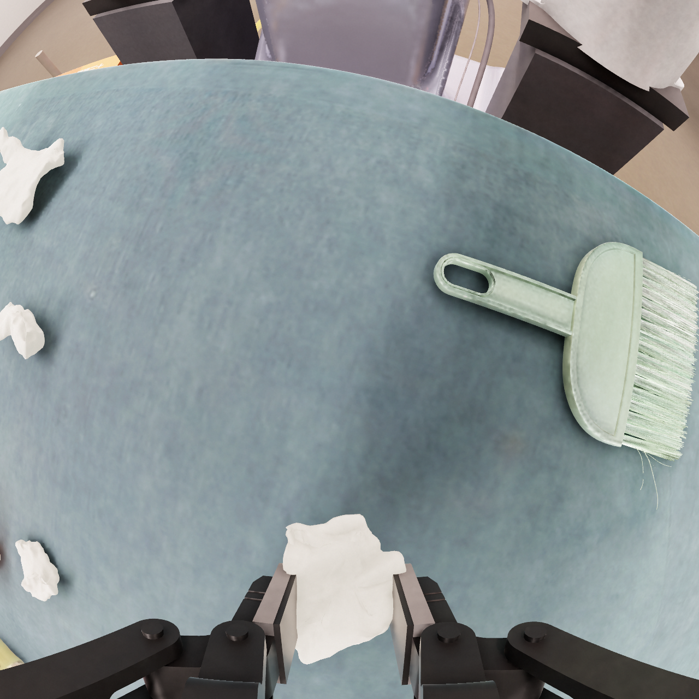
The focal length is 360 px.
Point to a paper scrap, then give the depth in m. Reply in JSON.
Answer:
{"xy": [331, 621], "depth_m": 0.087}

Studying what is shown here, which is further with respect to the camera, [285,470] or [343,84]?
[343,84]

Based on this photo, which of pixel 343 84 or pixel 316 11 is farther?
pixel 316 11

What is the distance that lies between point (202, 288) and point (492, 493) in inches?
7.01

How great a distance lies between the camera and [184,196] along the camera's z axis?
0.575 ft

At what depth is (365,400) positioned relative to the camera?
162mm

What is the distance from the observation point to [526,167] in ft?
0.578

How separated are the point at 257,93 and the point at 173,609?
32.0 centimetres

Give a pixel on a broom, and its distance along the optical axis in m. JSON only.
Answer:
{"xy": [595, 396], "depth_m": 0.153}

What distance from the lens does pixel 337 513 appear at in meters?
0.156

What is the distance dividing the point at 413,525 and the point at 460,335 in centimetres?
9.5

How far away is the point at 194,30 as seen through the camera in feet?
0.876

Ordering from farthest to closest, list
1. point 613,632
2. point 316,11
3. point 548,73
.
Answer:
point 316,11, point 548,73, point 613,632

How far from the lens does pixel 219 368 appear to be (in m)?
0.164

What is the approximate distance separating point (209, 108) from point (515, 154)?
0.644 ft

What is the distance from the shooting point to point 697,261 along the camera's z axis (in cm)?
17.0

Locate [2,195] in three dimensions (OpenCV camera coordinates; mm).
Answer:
(-254, -112, 153)

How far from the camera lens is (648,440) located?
152 millimetres

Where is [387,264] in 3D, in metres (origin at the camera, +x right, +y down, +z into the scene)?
(0.018, -0.042, 0.169)
